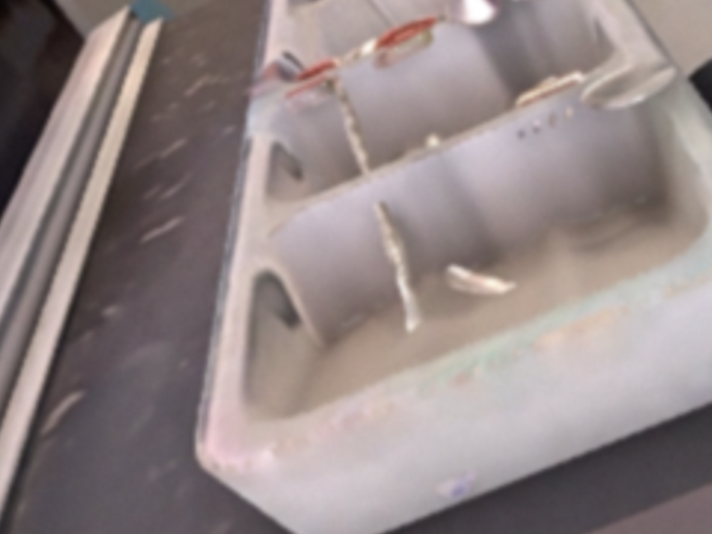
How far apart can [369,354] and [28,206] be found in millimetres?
307

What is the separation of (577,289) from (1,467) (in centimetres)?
25.8

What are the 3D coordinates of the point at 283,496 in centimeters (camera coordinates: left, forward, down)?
(1.9, 26.3, 6.3)

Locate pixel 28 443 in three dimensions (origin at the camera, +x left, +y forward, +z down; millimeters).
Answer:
(133, 405, 72)

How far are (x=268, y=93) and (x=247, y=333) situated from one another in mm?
161

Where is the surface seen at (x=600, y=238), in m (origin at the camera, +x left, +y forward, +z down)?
(-0.085, 0.306, -0.010)

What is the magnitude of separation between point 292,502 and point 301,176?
0.545 ft

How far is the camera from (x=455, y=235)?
13.07 inches

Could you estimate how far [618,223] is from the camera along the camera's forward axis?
0.313 meters

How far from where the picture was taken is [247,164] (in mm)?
377

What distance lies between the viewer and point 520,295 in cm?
29.0

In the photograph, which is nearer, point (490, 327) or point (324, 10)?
point (490, 327)

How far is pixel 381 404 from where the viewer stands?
241 millimetres

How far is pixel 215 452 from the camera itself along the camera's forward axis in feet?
0.849

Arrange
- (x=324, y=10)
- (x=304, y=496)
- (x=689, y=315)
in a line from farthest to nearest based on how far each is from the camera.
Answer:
(x=324, y=10) > (x=304, y=496) > (x=689, y=315)

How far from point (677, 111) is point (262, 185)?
6.41 inches

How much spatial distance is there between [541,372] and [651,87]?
3.70 inches

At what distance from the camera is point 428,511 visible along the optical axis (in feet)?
0.913

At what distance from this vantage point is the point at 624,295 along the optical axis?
0.740ft

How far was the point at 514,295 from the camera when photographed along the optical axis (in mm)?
293

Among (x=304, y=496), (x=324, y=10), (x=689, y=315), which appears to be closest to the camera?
(x=689, y=315)
